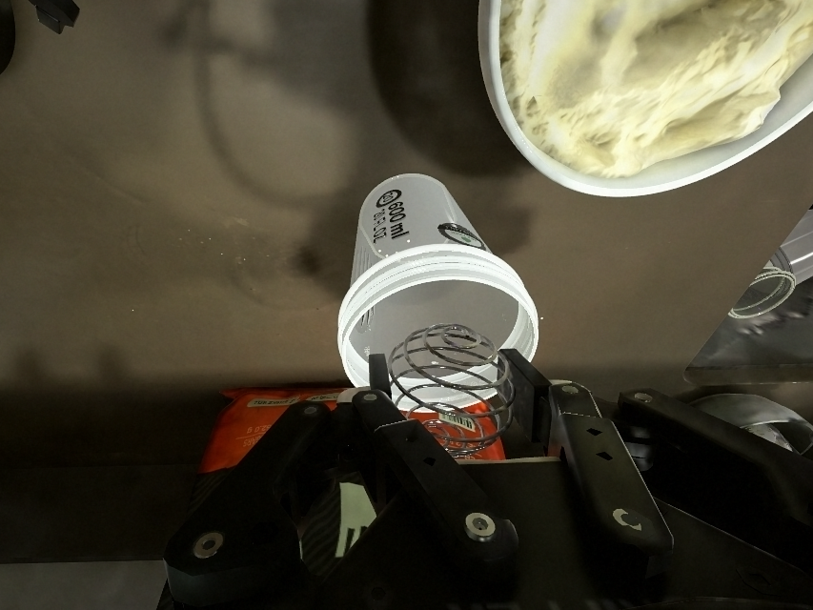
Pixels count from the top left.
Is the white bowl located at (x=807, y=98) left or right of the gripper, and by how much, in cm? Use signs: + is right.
16.4
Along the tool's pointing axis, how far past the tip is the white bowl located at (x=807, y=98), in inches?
1.2
